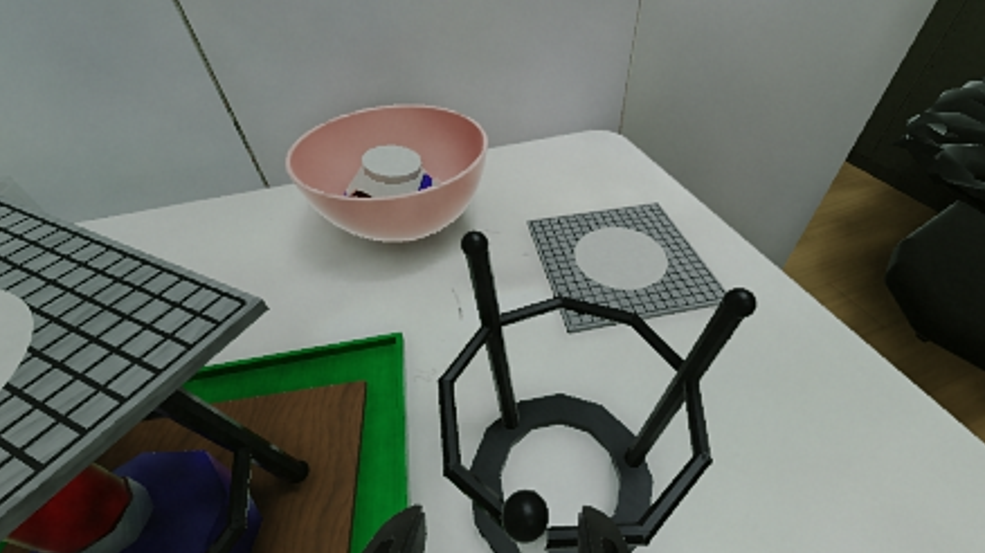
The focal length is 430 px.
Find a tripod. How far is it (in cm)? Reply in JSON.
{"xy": [520, 520], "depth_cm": 9.2}
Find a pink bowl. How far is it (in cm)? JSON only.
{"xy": [311, 162], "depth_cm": 34.3}
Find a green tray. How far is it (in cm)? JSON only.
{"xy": [392, 450], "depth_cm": 23.0}
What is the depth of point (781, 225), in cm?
76.4
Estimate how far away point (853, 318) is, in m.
1.249
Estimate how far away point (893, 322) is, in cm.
123.9
